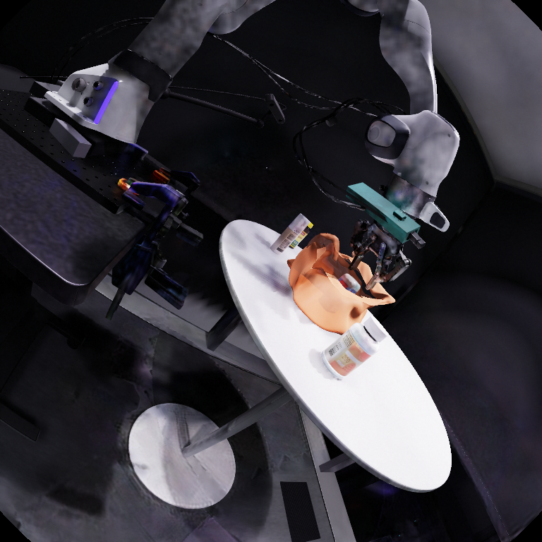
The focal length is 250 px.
In this photo, of the orange bag at (310, 266) and the pill bottle at (351, 346), the more distant one is the orange bag.
Seen from the camera, the white cylinder container at (279, 245) lies at a depth of 24.7 in.
The estimated distance from the orange bag at (310, 266) to the pill bottle at (351, 346) is 7.9 in.
Going straight from the spot at pixel (86, 281) to the white cylinder container at (279, 245) covers 19.6 in.
When the spot at pixel (138, 342) and the spot at pixel (135, 469) are compared by distance to the camera, the closer is the spot at pixel (135, 469).
Looking through the camera, the spot at pixel (488, 139) is about 46.2 in away.
The vector from the spot at pixel (364, 341) to the spot at pixel (124, 387) has a length of 48.7 in.
The depth of the spot at pixel (86, 281) is 6.5 in.
